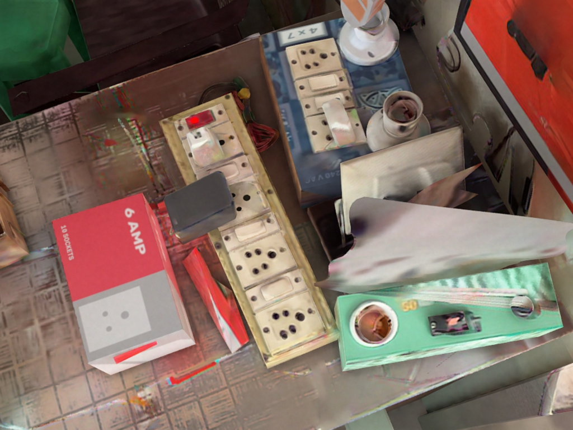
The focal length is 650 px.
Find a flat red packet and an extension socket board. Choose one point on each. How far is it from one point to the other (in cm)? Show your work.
Flat red packet: at (205, 283), depth ≈ 69.7 cm
Extension socket board: at (254, 274), depth ≈ 66.1 cm
Difference across the image ≈ 5.6 cm
Depth difference = 69.7 - 66.1 = 3.6 cm
Total distance = sqrt(difference across the image^2 + depth difference^2) = sqrt(5.6^2 + 3.6^2) = 6.7 cm
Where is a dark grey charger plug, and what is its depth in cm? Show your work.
Position in the image: (208, 211)
Opposite edges: (170, 222), (231, 192)
Span in the image = sqrt((231 - 170)^2 + (222 - 192)^2) = 68 px
Real span ≈ 6.7 cm
Depth = focal length * real span / span in the image = 650 * 6.7 / 68 = 64.0 cm
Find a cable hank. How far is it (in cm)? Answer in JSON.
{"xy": [240, 91], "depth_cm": 77.5}
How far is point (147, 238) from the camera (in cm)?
65.3
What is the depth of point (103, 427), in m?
0.664
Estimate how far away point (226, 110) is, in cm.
73.5
